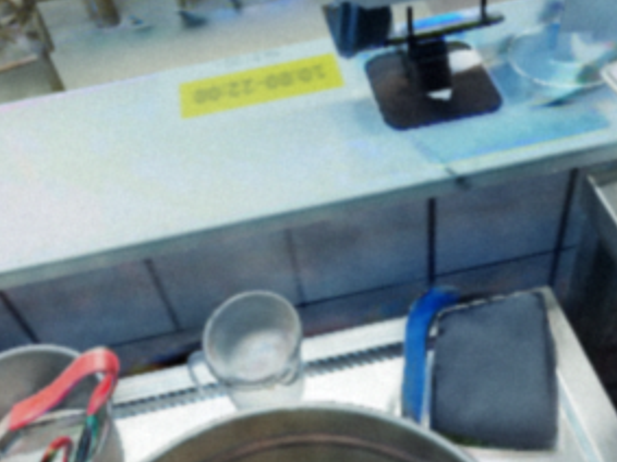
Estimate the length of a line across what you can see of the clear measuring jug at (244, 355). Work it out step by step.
Physical size ≈ 10.3 cm
Endpoints: (242, 294), (247, 406)
Apparent size = √((247 - 242)² + (406 - 294)²) = 112 px
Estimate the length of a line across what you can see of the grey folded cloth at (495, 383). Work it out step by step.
Physical size ≈ 15.4 cm
Endpoints: (495, 299), (495, 451)
Apparent size = 451 - 299 = 152 px
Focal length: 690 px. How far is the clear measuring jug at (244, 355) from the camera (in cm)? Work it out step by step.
Depth = focal length × physical size / apparent size = 690 × 10.3 / 112 = 63.5 cm
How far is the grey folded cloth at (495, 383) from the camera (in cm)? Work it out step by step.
Depth = focal length × physical size / apparent size = 690 × 15.4 / 152 = 69.9 cm
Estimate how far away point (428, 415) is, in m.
0.666
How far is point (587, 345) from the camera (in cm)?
83.9
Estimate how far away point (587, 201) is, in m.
0.701
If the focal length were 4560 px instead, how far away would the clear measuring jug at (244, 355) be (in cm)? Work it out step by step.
Depth = focal length × physical size / apparent size = 4560 × 10.3 / 112 = 419.4 cm
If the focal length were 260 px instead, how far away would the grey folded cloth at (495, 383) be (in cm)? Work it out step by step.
Depth = focal length × physical size / apparent size = 260 × 15.4 / 152 = 26.3 cm
